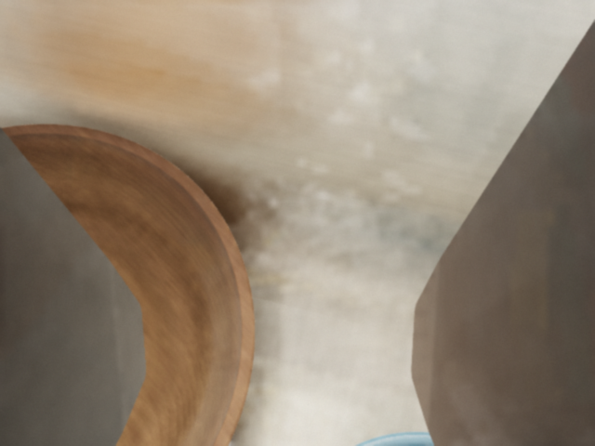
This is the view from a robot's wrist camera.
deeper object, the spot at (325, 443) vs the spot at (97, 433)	The spot at (325, 443).
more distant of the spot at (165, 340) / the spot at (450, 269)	The spot at (165, 340).
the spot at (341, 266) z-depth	12 inches.
